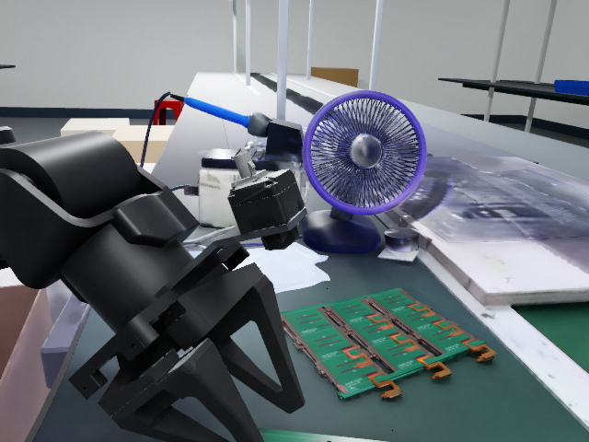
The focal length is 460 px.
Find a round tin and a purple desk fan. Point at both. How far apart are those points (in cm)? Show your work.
Round tin: pixel (396, 237), depth ≈ 57.6 cm
Purple desk fan: pixel (381, 161), depth ≈ 53.2 cm
Gap in the image plane ≈ 9.3 cm
Depth gap = 57.6 - 53.2 = 4.4 cm
Straight-line distance = √(gap in the image plane² + depth gap²) = √(9.3² + 4.4²) = 10.3 cm
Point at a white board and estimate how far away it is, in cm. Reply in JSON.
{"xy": [548, 265], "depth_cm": 52.0}
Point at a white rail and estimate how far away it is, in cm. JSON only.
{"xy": [571, 383], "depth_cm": 35.8}
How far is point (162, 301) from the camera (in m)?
0.211
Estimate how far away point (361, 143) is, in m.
0.514
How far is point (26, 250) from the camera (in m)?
0.223
